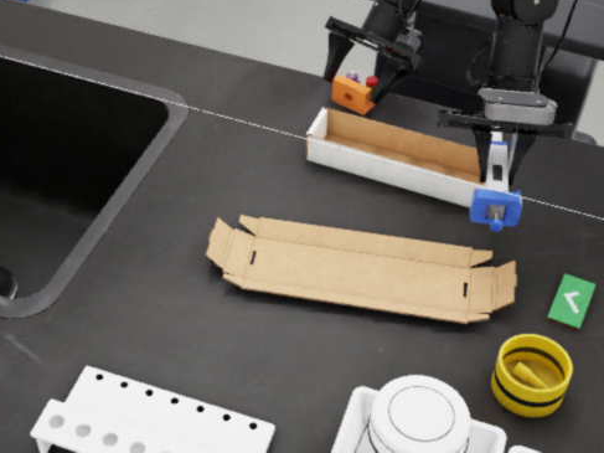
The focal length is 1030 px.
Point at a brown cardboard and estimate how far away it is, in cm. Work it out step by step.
Pixel: (368, 256)
Endpoints: (208, 245), (514, 293)
Apparent span = √((514 − 208)² + (293 − 245)²) = 310 px
True span ≈ 39.2 cm
Distance = focal length × true span / apparent span = 1030 × 39.2 / 310 = 130.2 cm
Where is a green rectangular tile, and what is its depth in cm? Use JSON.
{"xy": [574, 305], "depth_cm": 128.7}
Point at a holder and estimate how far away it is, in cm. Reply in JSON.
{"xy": [360, 98], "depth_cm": 154.6}
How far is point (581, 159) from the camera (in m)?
1.484
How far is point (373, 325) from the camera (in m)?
1.281
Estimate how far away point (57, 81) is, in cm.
167.7
